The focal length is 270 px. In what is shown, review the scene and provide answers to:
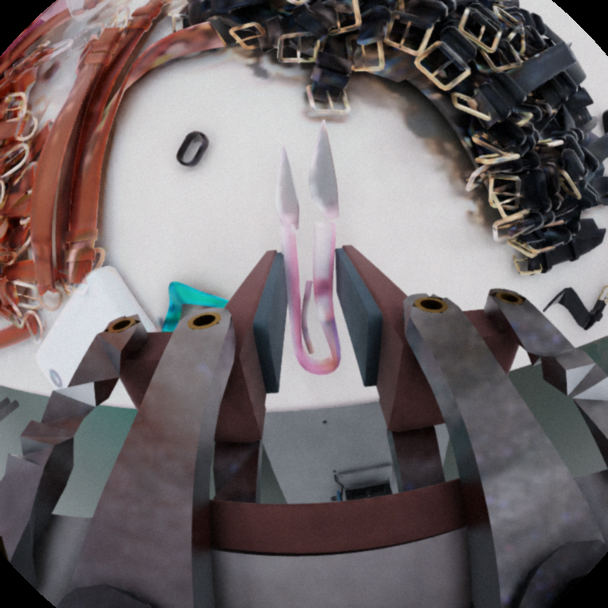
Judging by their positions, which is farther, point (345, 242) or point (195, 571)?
point (345, 242)

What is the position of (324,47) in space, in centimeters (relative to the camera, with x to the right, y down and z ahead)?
(1.2, -15.1, 10.8)

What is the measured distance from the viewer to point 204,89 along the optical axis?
138 millimetres

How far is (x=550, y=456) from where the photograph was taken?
1.4cm

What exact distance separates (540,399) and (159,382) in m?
1.95

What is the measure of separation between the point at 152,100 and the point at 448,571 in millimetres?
246

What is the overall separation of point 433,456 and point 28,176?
31.0 centimetres

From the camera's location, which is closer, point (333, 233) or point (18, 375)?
point (333, 233)

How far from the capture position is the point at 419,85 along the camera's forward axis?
0.13 metres

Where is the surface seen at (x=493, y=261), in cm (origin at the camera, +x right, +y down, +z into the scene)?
(14.5, -3.2, 17.0)

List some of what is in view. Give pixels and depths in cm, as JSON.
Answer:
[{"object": "teal fabric strip", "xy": [191, 296], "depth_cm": 15.7}, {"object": "brown strap", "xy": [56, 154], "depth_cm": 11.2}, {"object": "black buckled strap", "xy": [581, 245], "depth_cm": 15.5}, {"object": "pink thread snips", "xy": [287, 204], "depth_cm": 10.1}]

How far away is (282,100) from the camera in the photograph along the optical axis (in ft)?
0.47

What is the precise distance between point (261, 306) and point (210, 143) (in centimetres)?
14.9

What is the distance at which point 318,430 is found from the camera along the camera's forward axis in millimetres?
668

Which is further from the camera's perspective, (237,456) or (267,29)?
(267,29)

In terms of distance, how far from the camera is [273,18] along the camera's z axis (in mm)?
95

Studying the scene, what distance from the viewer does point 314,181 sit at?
97mm

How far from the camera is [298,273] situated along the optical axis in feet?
0.34
